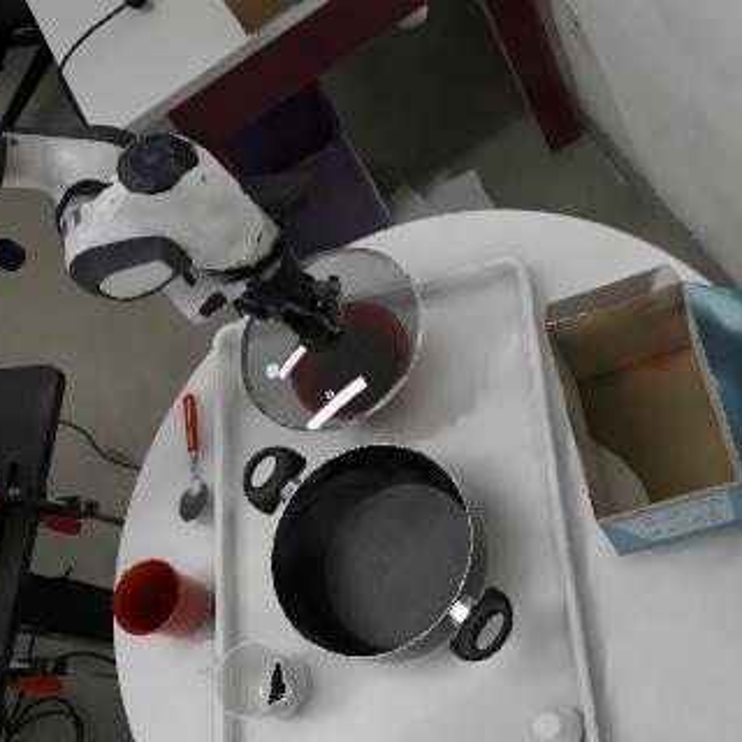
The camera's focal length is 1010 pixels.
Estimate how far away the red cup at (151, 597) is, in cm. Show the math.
Physical span ≈ 11.4 cm
Edge pixels: (114, 593), (210, 604)
Span in pixels = √((210 - 114)² + (604 - 593)²) = 97 px
Distance = focal length · physical span / span in pixels = 1010 · 11.4 / 97 = 118.7 cm
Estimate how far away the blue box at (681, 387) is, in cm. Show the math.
Physical span ≈ 30.0 cm
Edge pixels: (642, 271), (728, 526)
Span in pixels = √((728 - 642)² + (526 - 271)²) = 269 px
Distance = focal length · physical span / span in pixels = 1010 · 30.0 / 269 = 112.6 cm
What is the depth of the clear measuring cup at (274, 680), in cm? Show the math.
Physical span ≈ 10.1 cm
Edge pixels: (215, 680), (306, 680)
Span in pixels = 306 - 215 = 91 px
Distance = focal length · physical span / span in pixels = 1010 · 10.1 / 91 = 112.1 cm
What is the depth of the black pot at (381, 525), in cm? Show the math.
Physical span ≈ 25.5 cm
Edge pixels: (375, 443), (380, 665)
Span in pixels = √((380 - 375)² + (665 - 443)²) = 222 px
Distance = focal length · physical span / span in pixels = 1010 · 25.5 / 222 = 116.0 cm
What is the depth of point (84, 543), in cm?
224.3
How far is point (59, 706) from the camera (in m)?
2.111
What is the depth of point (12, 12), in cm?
224.5
